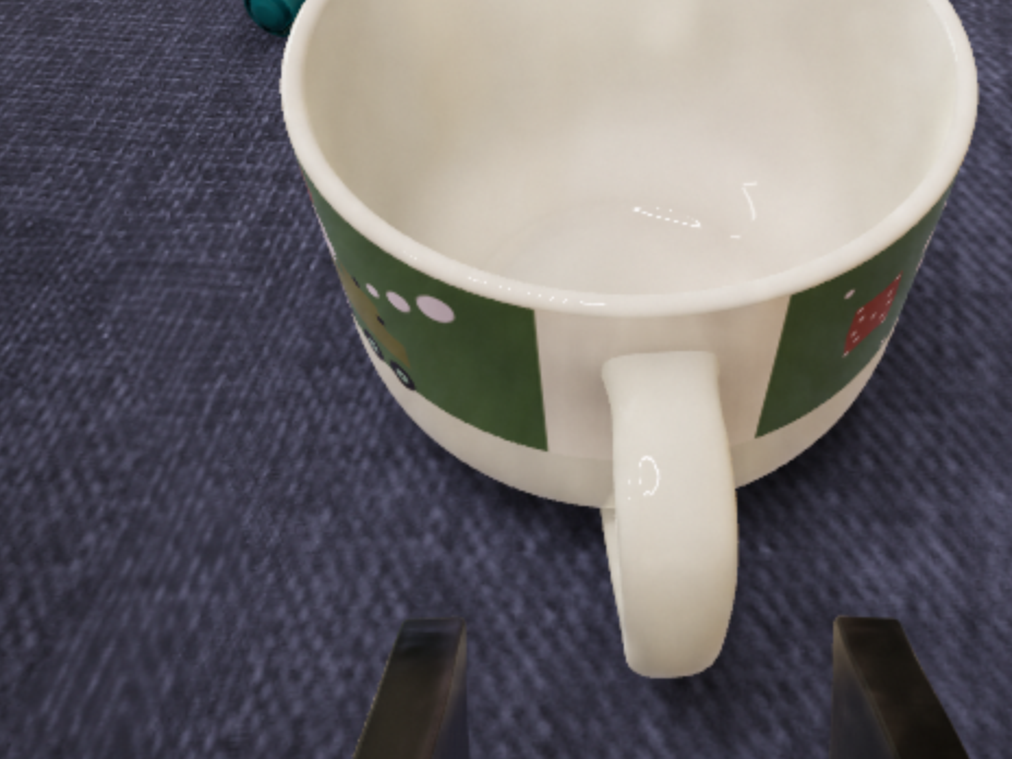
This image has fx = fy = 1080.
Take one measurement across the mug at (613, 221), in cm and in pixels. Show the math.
Real span ≈ 11.7 cm
Edges: (288, 43), (876, 366)
Span in pixels = sqrt((876 - 288)^2 + (366 - 43)^2) = 671 px
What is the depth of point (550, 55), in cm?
25.4
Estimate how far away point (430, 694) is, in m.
0.107
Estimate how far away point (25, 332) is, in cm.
25.8
